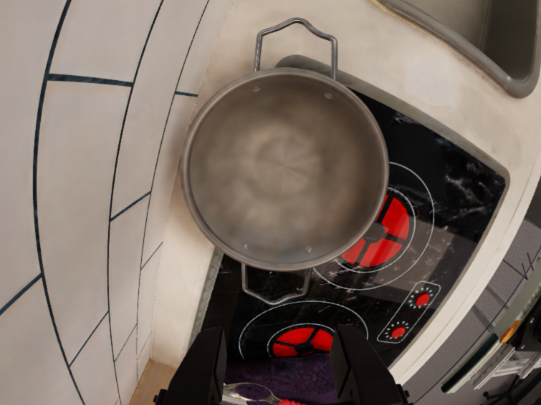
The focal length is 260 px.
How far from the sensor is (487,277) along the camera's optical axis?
0.18m

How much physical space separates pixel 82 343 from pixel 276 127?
141 millimetres

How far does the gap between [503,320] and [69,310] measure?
403 mm

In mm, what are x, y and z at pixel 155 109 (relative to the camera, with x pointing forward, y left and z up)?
(94, 46, 37)

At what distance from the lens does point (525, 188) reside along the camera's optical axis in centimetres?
14.8

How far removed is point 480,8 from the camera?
0.15m

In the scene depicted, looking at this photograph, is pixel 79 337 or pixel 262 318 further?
pixel 262 318

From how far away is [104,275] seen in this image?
0.09 m

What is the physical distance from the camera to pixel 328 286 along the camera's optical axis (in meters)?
0.17

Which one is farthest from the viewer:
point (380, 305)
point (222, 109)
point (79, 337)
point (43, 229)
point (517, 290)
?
point (517, 290)

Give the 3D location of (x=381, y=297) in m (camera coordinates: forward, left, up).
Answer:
(0.176, -0.083, -0.071)

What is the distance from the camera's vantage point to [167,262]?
17.5cm

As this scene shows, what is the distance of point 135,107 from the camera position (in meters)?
0.08

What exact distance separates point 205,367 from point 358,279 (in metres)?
0.12

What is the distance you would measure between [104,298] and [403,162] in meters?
0.17

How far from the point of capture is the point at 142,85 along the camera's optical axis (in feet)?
0.25

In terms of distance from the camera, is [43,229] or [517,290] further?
[517,290]
